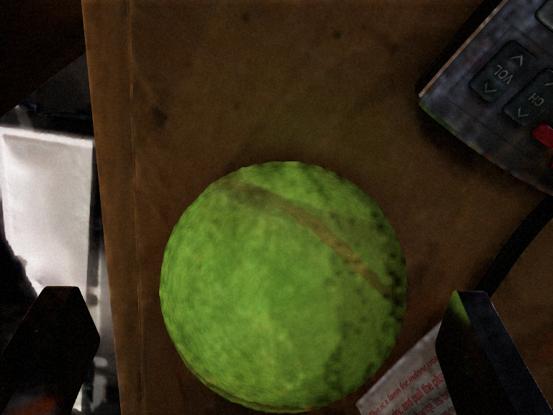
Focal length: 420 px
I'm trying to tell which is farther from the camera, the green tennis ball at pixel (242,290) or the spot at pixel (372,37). the spot at pixel (372,37)
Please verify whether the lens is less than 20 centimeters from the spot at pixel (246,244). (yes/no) yes
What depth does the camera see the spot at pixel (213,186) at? about 0.100 meters
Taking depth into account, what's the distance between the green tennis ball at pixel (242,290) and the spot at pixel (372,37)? about 0.069 meters
